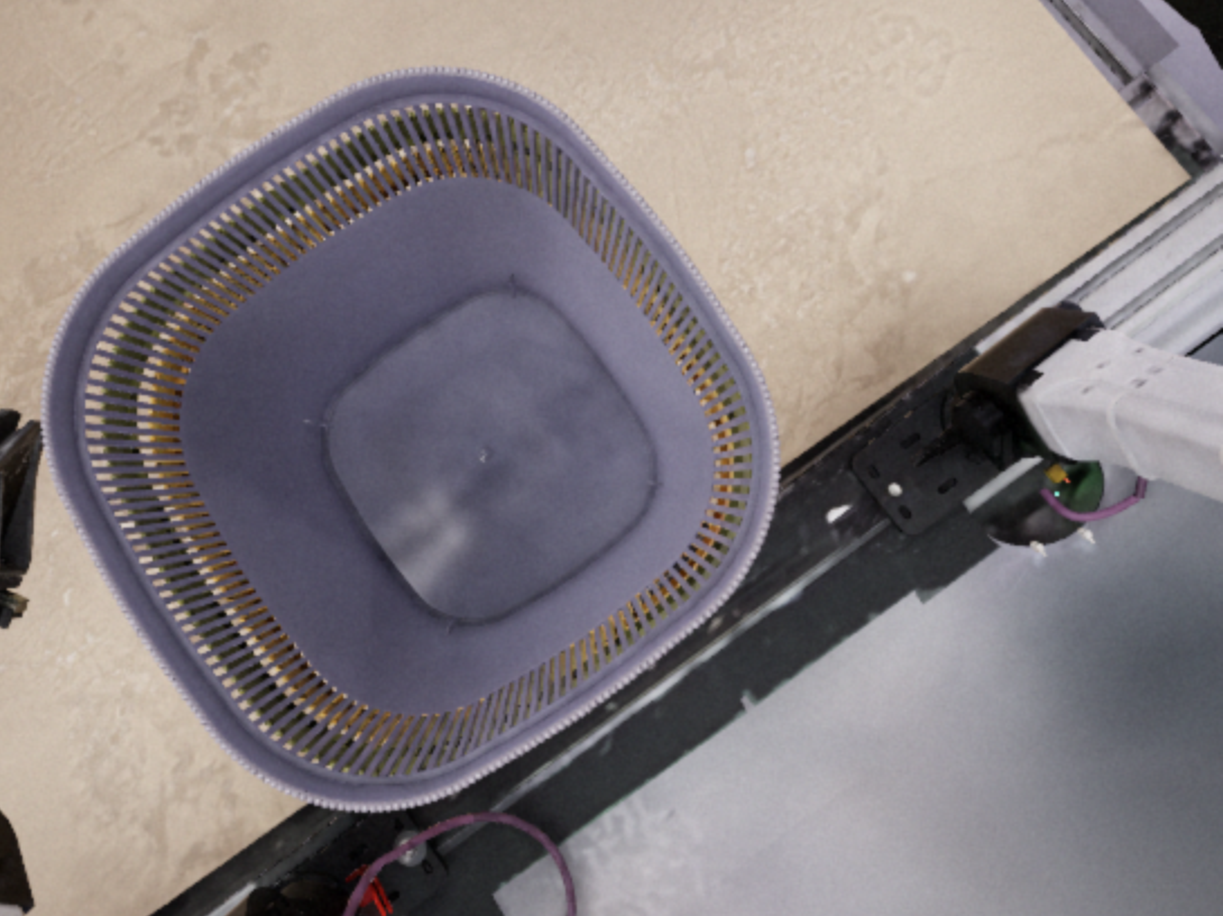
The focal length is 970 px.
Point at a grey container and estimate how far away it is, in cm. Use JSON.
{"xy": [438, 506], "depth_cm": 65.5}
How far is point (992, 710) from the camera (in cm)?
69.2
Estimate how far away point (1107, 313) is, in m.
0.713
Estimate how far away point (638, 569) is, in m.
0.500
